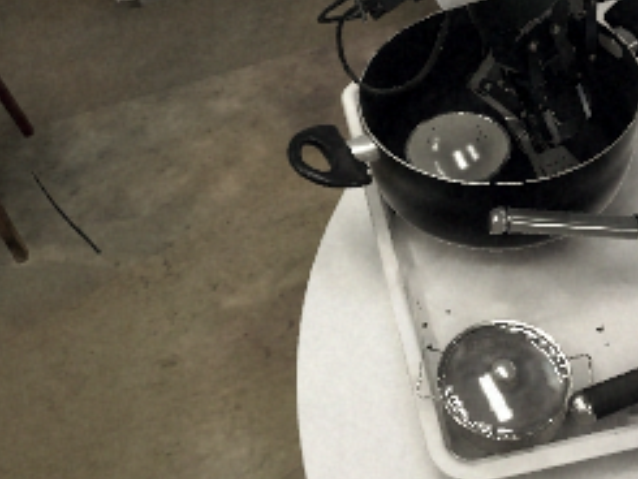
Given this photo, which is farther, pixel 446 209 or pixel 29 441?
pixel 29 441

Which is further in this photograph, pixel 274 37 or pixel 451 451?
pixel 274 37

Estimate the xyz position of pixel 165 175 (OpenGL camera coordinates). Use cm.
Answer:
(-36.0, 15.2, -186.6)

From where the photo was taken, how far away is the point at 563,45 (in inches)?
24.99

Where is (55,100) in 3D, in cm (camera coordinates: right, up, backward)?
(-70.3, 37.6, -212.7)

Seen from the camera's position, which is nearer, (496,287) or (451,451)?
(451,451)

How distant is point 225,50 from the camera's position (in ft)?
7.025

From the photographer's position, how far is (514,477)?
56.5 centimetres

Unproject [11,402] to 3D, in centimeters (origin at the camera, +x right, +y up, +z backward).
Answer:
(-57.9, -30.6, -154.3)

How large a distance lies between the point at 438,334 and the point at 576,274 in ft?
0.422

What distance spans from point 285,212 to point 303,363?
1083mm

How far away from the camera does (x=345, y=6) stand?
85.80 inches

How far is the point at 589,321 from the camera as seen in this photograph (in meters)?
0.625

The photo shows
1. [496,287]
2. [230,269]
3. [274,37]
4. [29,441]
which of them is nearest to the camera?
[496,287]

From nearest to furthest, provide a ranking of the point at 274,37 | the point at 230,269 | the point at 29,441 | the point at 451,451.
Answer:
the point at 451,451 < the point at 29,441 < the point at 230,269 < the point at 274,37

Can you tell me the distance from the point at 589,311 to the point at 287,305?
3.217 feet

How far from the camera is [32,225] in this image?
1.838m

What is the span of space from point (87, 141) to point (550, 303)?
62.41 inches

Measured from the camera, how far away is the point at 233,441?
1.408 meters

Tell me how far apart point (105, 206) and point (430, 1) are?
3.387 ft

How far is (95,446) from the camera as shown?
145.1 cm

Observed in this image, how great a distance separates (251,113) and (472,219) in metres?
1.389

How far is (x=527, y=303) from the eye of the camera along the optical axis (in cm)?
64.6
